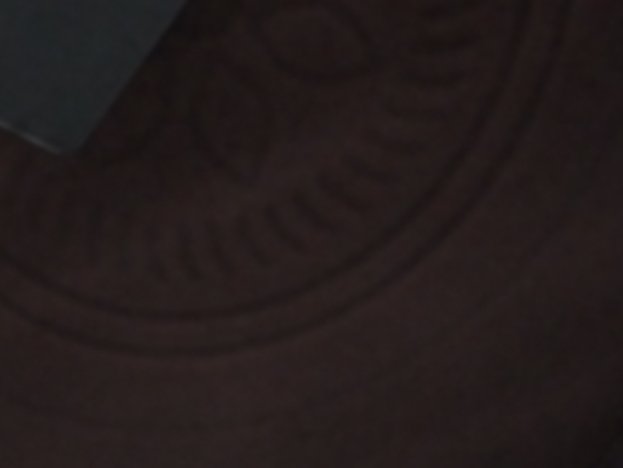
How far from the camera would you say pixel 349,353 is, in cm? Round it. Approx. 9 centimeters.
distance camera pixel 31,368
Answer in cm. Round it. Approx. 8 centimeters.
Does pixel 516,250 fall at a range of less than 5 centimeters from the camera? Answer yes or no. No.
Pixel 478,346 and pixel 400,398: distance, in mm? Approx. 7 millimeters.
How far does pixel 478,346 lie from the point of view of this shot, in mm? Approx. 89 millimeters.
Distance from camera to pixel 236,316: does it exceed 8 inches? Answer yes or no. No.
